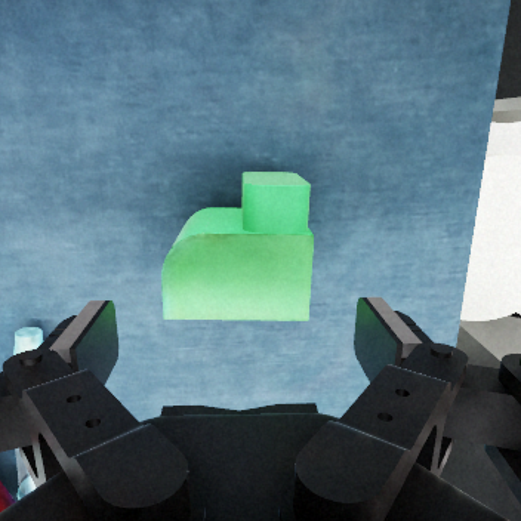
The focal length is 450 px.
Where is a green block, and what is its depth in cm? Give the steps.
Location: (240, 274)
Opposite edges: (173, 245), (313, 246)
Size in pixels = √((313 - 173)² + (246 - 245)²) = 140 px
Physical size ≈ 5.6 cm
Distance from the camera = focal length · physical size / size in pixels = 450 · 5.6 / 140 = 18.0 cm
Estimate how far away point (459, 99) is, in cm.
22.0
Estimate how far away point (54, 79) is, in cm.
21.5
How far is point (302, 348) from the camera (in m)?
0.263
